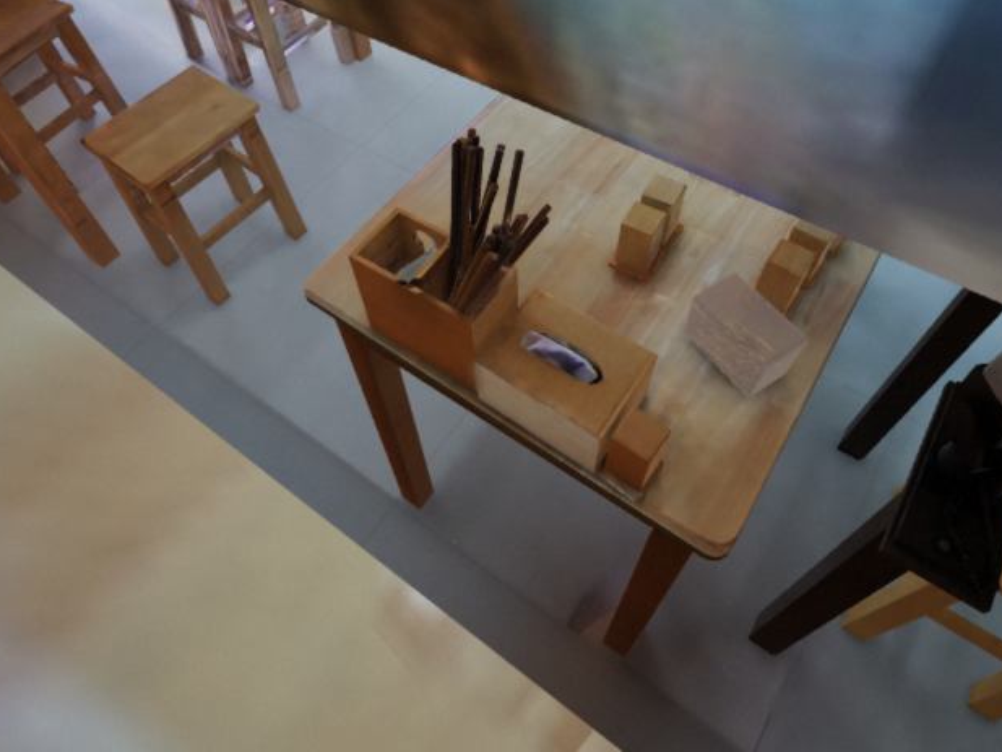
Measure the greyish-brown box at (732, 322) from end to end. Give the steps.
Actual size ≈ 13.1 cm
Opposite edges: (701, 291), (784, 374)
Size in the image = sqrt((784 - 701)^2 + (374 - 291)^2) = 117 px
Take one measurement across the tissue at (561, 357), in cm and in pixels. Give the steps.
Actual size ≈ 8.8 cm
Opposite edges: (523, 336), (595, 376)
Size in the image = sqrt((595 - 523)^2 + (376 - 336)^2) = 82 px
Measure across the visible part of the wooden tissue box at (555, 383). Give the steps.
Actual size ≈ 14.3 cm
Opposite edges: (526, 429), (596, 321)
Size in the image = sqrt((596 - 526)^2 + (429 - 321)^2) = 129 px
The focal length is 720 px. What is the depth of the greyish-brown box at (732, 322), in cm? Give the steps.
Depth = focal length * actual size / size in the image = 720 * 13.1 / 117 = 80.6 cm
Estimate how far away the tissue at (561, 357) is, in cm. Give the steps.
Depth = focal length * actual size / size in the image = 720 * 8.8 / 82 = 77.3 cm
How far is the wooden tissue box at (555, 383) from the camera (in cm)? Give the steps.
Depth = focal length * actual size / size in the image = 720 * 14.3 / 129 = 79.8 cm
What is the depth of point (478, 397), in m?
0.838
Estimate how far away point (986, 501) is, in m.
0.675
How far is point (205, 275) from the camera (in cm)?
178.6
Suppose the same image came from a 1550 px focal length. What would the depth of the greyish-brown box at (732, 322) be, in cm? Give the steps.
Depth = focal length * actual size / size in the image = 1550 * 13.1 / 117 = 173.5 cm
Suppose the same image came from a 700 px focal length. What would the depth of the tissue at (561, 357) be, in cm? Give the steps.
Depth = focal length * actual size / size in the image = 700 * 8.8 / 82 = 75.1 cm
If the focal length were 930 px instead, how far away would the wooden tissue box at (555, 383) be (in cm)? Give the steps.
Depth = focal length * actual size / size in the image = 930 * 14.3 / 129 = 103.1 cm
